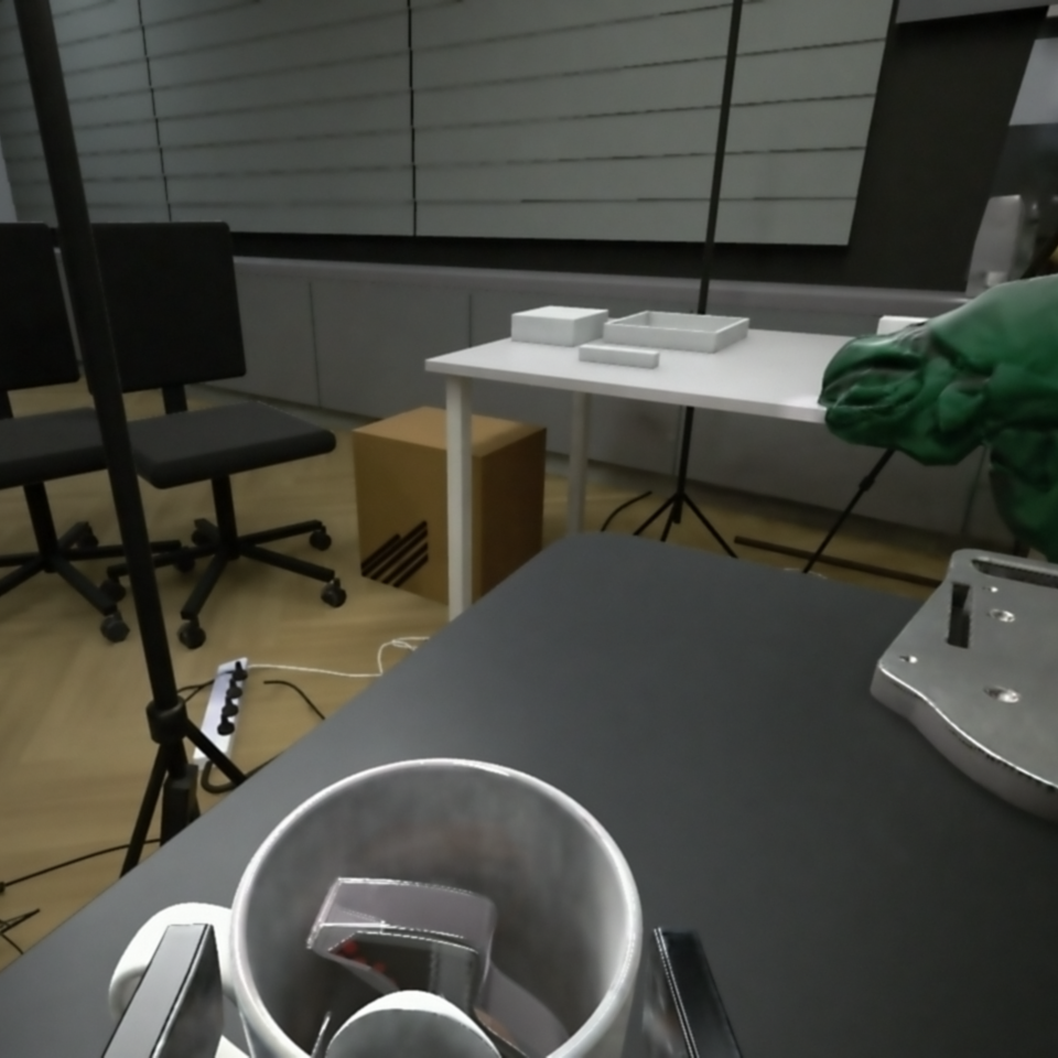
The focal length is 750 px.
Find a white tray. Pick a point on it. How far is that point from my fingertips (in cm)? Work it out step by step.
Where the fingertips would meet: pixel (432, 939), depth ≈ 12.6 cm
White tray: pixel (630, 330), depth ≈ 168.3 cm
Forward = object depth - fingertip depth = 168.3 - 12.6 = 155.7 cm
Right of the fingertips ≈ 37.4 cm
Down from the fingertips ≈ -51.6 cm
Total distance = sqrt(forward^2 + right^2 + down^2) = sqrt(155.7^2 + 37.4^2 + (-51.6)^2) = 168.2 cm
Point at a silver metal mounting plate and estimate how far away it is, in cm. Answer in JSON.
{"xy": [1027, 678], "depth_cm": 41.6}
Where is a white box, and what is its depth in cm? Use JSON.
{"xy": [590, 327], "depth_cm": 173.1}
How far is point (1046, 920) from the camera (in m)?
0.297
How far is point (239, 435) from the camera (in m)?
1.923
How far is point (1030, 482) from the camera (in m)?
1.008
